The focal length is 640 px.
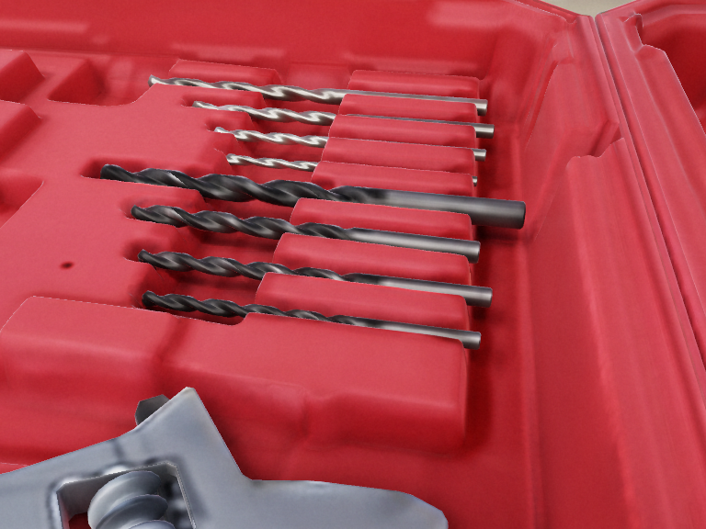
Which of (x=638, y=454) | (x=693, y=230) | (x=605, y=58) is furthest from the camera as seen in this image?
(x=605, y=58)

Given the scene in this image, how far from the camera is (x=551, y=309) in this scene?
12.3 centimetres

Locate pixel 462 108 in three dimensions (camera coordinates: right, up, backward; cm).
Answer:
(3.1, 4.5, -18.5)

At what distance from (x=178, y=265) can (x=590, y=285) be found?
0.276 feet

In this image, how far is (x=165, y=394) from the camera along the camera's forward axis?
11.6 cm

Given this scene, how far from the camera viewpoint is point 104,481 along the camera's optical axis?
0.10 meters

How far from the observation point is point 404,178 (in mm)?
157

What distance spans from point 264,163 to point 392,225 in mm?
46

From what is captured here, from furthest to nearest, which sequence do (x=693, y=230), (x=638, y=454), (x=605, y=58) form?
1. (x=605, y=58)
2. (x=693, y=230)
3. (x=638, y=454)

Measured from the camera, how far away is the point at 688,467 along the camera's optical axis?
0.07 metres

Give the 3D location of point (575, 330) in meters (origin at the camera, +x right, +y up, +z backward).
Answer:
(0.036, -0.011, -0.106)

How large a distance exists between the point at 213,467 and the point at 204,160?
92mm

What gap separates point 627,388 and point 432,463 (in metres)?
0.04

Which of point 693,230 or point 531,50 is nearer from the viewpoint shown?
point 693,230

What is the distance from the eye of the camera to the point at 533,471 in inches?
4.25

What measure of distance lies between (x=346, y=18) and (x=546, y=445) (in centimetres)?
14.7

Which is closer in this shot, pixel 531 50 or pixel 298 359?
pixel 298 359

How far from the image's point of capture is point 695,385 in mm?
82

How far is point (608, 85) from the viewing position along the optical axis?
0.482 ft

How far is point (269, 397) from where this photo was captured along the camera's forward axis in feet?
0.37

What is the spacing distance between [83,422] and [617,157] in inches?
4.47

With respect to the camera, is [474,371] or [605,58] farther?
[605,58]

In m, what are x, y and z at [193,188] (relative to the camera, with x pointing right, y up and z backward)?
(-0.040, 0.019, -0.158)
